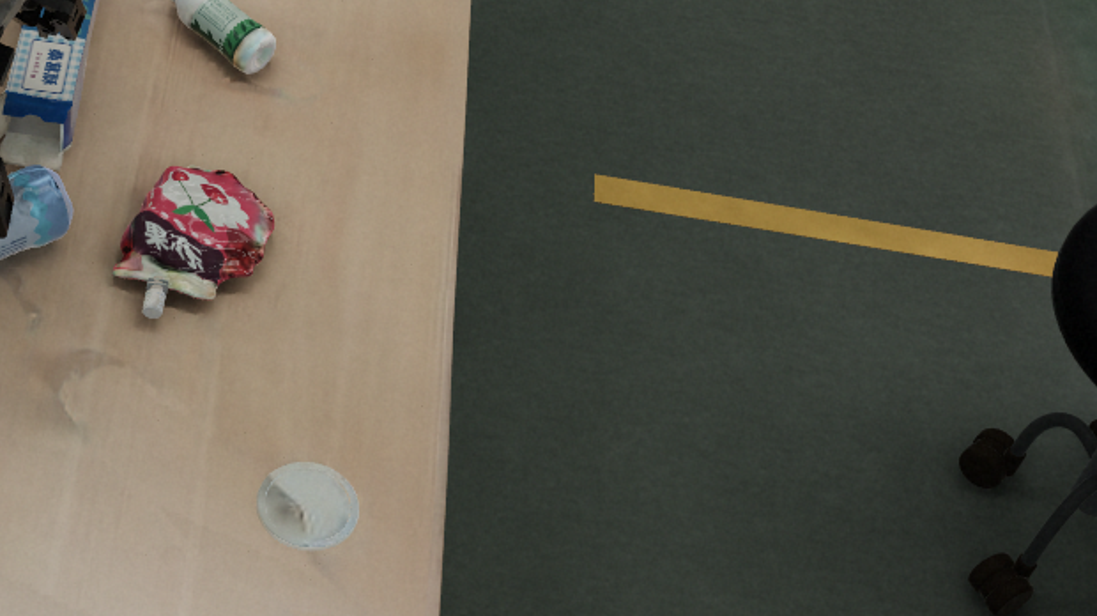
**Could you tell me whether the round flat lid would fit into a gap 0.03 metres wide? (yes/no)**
No

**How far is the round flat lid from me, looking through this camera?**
~1.62 metres

